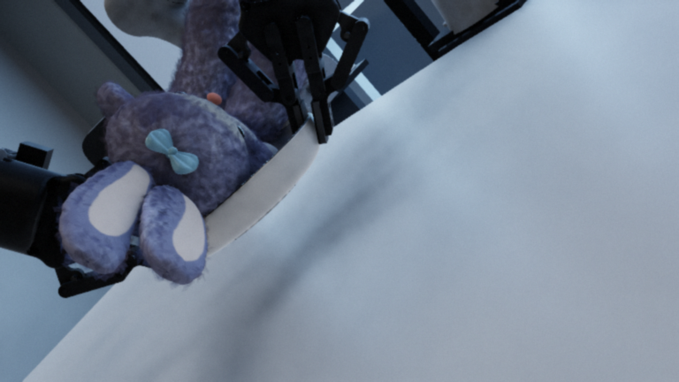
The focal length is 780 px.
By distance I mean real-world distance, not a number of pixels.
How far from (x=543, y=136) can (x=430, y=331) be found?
6.67 inches

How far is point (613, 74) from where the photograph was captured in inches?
19.46

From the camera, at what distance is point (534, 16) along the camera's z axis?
0.777 meters

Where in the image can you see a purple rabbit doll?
[202,102]

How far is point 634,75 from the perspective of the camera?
468 millimetres

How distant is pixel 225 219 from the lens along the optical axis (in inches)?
23.78

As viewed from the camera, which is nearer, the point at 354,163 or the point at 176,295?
the point at 354,163

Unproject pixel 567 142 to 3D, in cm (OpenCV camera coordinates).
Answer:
(13.5, -2.9, 46.0)

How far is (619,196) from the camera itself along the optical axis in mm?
364

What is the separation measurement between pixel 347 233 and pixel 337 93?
27.28 inches

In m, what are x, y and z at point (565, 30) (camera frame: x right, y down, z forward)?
(0.191, -0.135, 0.655)

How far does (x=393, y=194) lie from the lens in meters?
0.636

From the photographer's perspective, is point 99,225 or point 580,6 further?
point 580,6

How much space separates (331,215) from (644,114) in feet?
1.196

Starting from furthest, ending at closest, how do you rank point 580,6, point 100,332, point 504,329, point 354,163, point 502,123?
point 100,332, point 354,163, point 580,6, point 502,123, point 504,329

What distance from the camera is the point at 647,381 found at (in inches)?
9.99

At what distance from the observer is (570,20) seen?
0.667 meters

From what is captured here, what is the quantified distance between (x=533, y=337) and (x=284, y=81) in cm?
37.4
